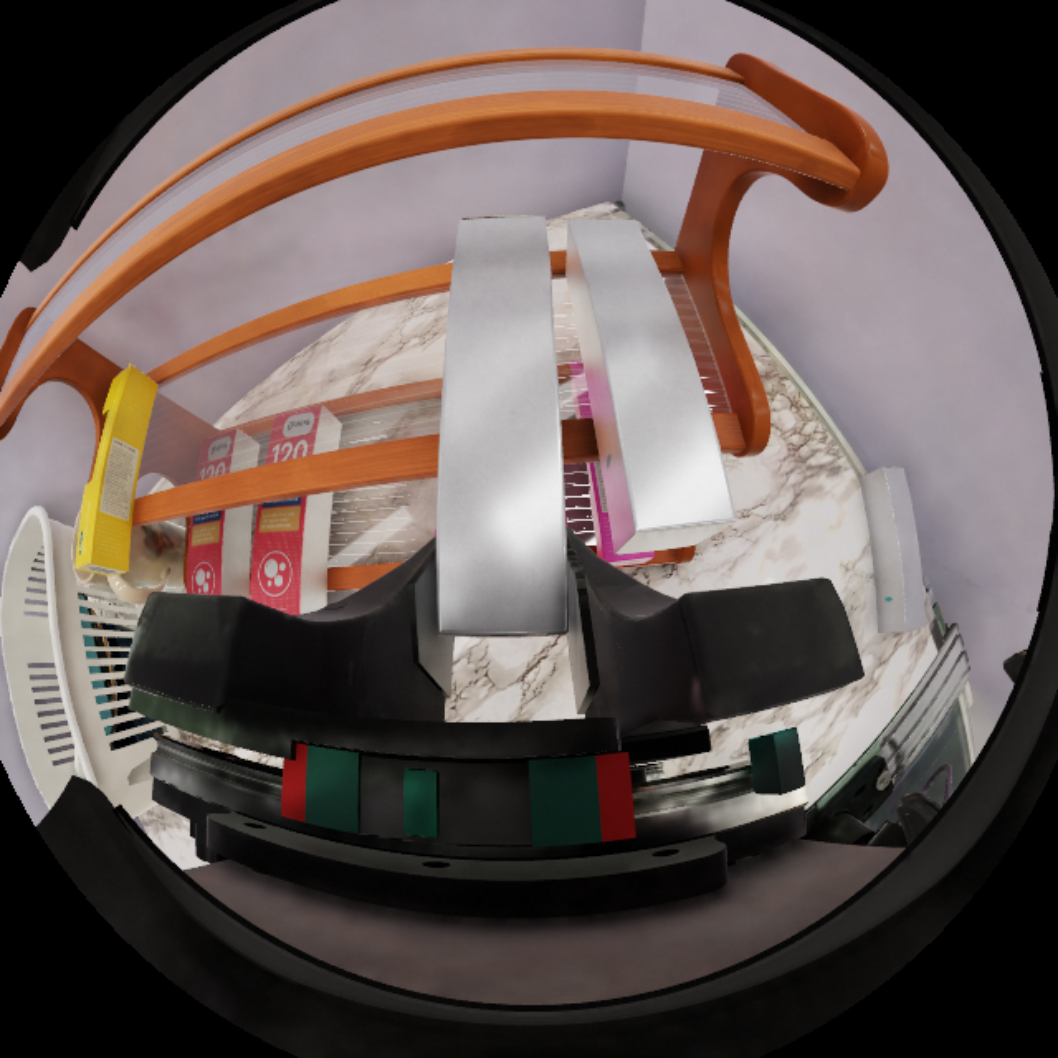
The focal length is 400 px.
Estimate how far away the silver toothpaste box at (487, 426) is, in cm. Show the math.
Physical span ≈ 3.8 cm
Opposite edges: (439, 426), (561, 426)
Span in the image = 561 − 439 = 122 px
Distance from the camera = focal length × physical span ÷ span in the image = 400 × 3.8 ÷ 122 = 12.5 cm
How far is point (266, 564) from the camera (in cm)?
27.4
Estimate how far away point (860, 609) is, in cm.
30.4
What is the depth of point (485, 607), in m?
0.110
